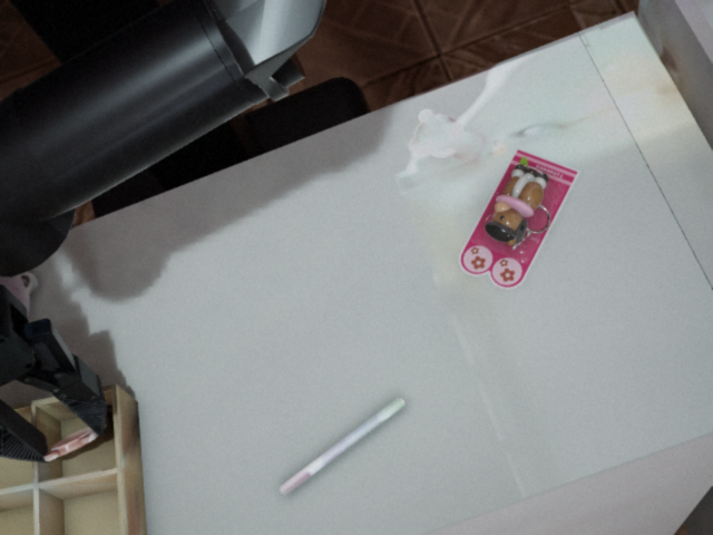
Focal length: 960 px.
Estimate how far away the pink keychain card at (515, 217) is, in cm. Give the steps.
Real size: about 6.2 cm
Edge pixels: (486, 203), (547, 234)
Size in the image = sqrt((547 - 486)^2 + (234 - 203)^2) = 68 px
Distance from the camera = focal length * real size / size in the image = 960 * 6.2 / 68 = 87.5 cm
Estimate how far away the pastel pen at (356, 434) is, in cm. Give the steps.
Real size: about 12.6 cm
Edge pixels: (280, 492), (403, 400)
Size in the image = sqrt((403 - 280)^2 + (492 - 400)^2) = 154 px
Distance from the camera = focal length * real size / size in the image = 960 * 12.6 / 154 = 78.5 cm
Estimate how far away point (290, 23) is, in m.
0.49
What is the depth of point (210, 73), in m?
0.54
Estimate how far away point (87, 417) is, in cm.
77.0
